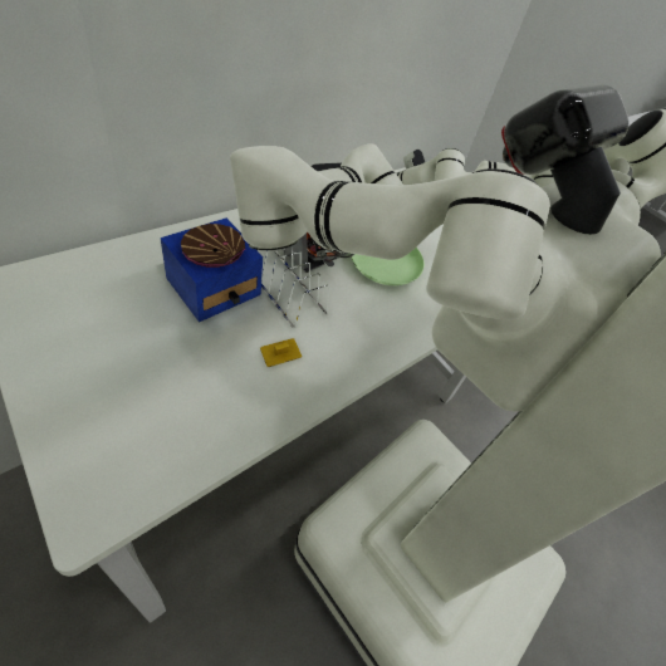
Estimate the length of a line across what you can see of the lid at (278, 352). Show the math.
Physical size ≈ 6.7 cm
Endpoints: (264, 357), (297, 347)
Size in the image = √((297 − 264)² + (357 − 347)²) = 34 px
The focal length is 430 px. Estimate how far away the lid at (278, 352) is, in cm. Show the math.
Depth = focal length × physical size / size in the image = 430 × 6.7 / 34 = 84.7 cm
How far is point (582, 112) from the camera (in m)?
0.457
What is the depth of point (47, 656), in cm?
100.2
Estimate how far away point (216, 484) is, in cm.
67.7
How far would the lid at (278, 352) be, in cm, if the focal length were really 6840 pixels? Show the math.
Depth = focal length × physical size / size in the image = 6840 × 6.7 / 34 = 1347.9 cm
